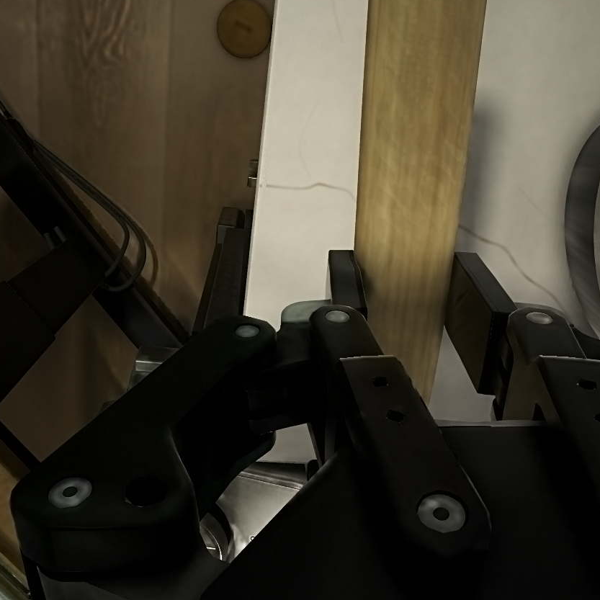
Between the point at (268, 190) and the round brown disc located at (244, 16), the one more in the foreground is the point at (268, 190).
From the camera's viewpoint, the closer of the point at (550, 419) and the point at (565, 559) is the point at (565, 559).
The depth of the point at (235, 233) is 96 cm.
